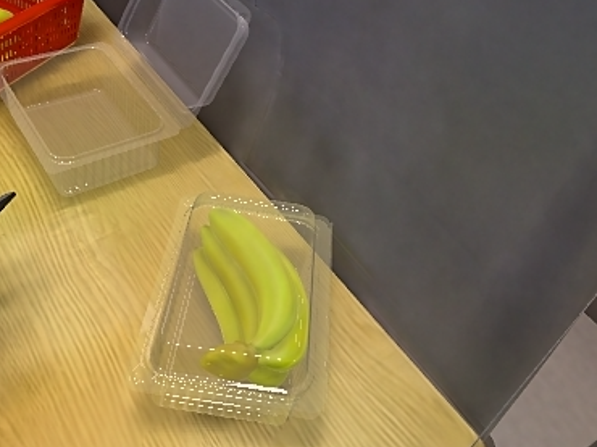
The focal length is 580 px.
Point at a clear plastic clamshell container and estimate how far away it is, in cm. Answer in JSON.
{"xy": [229, 279], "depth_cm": 48.8}
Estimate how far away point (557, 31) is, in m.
0.40
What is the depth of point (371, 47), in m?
0.54
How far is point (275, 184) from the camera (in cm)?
72.3
